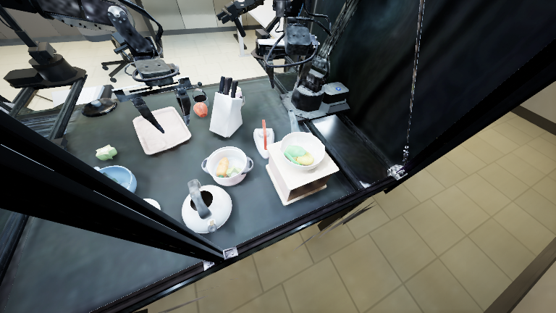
[request] What's the range from the camera to the white knife block at 223,120?
[reply] Roughly 22.2 inches.
[request] Report the depth value at the white kettle at 198,208.
[reply] 13.4 inches.
[request] Where along the depth axis is the white toy iron at 261,136, counting from the camera?
[reply] That's 22.8 inches.
[request] Tell me the distance between the camera and the starfruit at 109,152.
[reply] 19.9 inches or so.
[request] The surface at 464,264 — depth?
[reply] Its depth is about 43.2 inches.
[request] How far back from the lens is the surface at 78,239?
[reply] The surface at 78,239 sits about 15.3 inches away.
